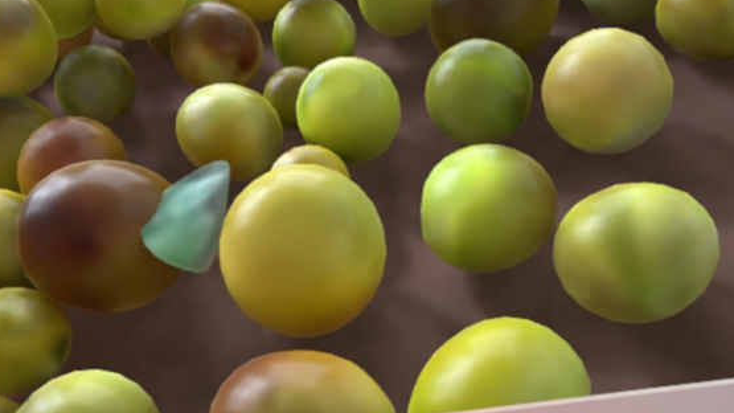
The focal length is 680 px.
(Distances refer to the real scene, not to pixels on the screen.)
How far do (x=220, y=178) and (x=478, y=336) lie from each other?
9.2 centimetres

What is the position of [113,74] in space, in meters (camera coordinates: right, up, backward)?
(-0.097, 0.050, -0.260)

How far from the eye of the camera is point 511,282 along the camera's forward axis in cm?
18.3

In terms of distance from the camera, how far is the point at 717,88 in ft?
0.706

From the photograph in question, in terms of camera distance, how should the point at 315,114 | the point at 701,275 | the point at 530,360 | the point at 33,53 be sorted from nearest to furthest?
the point at 530,360, the point at 701,275, the point at 315,114, the point at 33,53

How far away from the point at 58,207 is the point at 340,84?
8.5 centimetres

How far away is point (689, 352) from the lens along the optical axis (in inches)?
6.24

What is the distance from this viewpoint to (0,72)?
22.2 cm

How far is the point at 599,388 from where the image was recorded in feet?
0.517

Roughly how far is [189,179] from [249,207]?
0.047 m

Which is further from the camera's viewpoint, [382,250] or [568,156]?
[568,156]

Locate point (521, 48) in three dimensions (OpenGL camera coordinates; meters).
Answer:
(0.051, 0.052, -0.223)

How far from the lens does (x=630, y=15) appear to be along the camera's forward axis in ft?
0.764

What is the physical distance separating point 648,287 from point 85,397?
122 millimetres

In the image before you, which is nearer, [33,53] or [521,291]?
[521,291]

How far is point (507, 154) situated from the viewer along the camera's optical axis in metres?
0.170

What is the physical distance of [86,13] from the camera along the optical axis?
0.838 ft

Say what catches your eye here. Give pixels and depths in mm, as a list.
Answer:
- round brownish fruit [201, 56]: 249 mm
